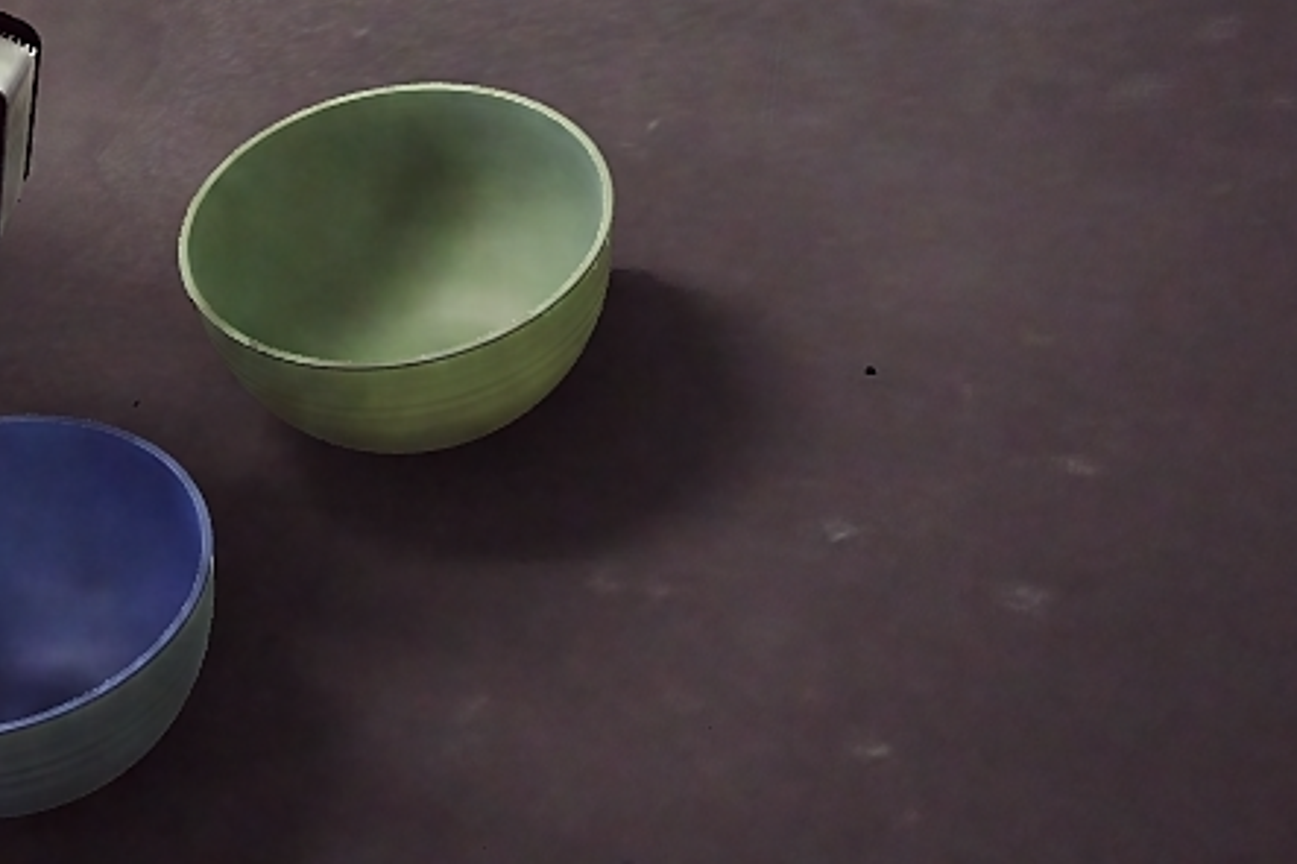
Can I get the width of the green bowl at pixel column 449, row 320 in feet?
around 0.5 ft
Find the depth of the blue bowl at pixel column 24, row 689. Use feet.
around 5.8 ft
